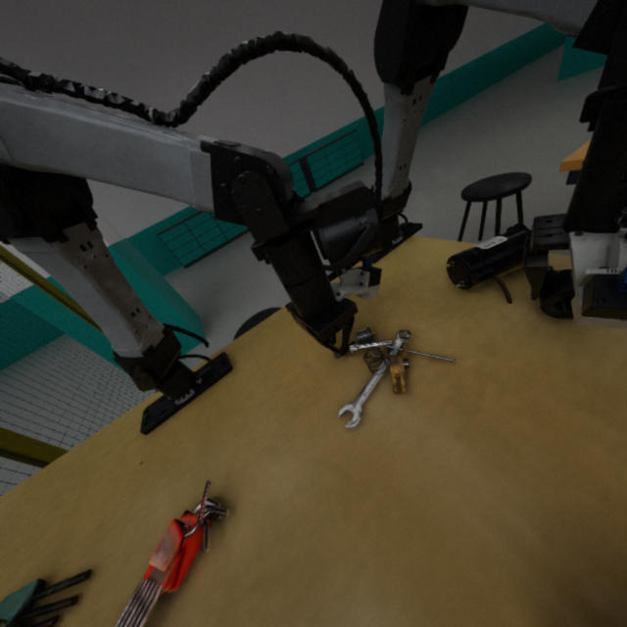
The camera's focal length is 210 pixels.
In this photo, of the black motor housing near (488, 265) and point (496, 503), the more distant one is the black motor housing near (488, 265).
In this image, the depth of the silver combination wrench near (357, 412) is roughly 11.1 inches.
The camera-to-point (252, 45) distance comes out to 6.3 inches.
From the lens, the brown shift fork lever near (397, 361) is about 11.7 inches away.
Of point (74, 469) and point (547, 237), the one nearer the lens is point (547, 237).
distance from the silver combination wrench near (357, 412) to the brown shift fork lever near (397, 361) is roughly 3.5 inches
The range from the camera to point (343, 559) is 7.7 inches.
